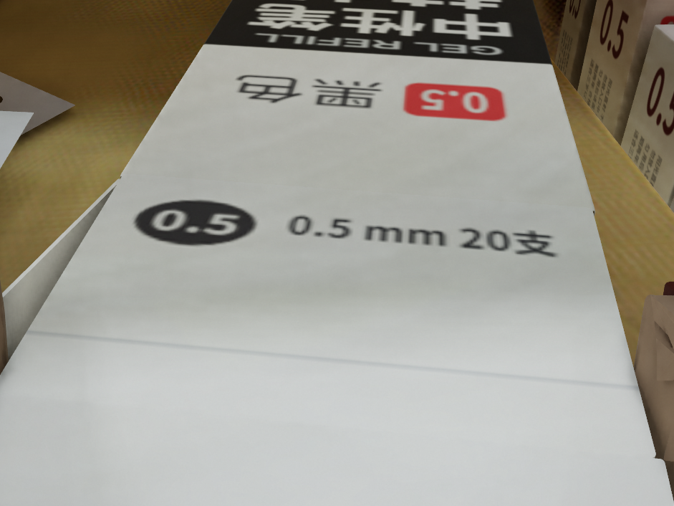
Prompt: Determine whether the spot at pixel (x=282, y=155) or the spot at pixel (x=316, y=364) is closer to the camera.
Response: The spot at pixel (x=316, y=364)

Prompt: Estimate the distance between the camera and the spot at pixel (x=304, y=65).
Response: 12 cm

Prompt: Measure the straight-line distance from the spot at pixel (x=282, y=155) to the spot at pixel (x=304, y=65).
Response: 3 cm

